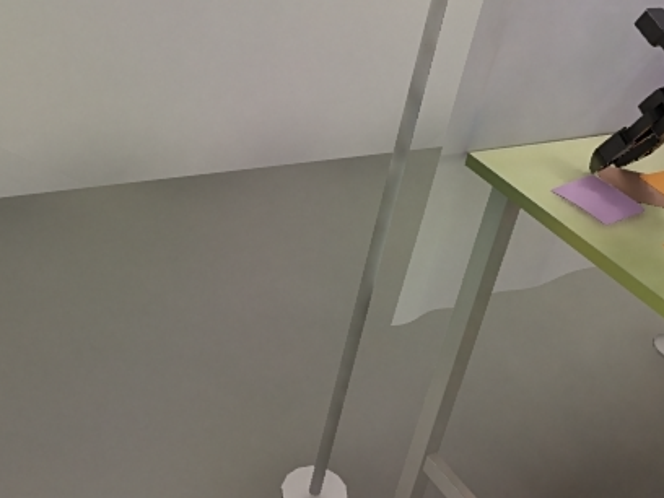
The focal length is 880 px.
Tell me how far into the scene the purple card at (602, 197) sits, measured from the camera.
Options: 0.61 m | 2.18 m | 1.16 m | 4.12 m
1.16 m
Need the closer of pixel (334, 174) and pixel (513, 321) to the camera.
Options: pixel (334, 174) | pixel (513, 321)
pixel (513, 321)
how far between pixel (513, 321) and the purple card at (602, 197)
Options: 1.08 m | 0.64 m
1.08 m
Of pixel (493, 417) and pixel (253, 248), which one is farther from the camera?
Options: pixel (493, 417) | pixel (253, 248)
pixel (253, 248)
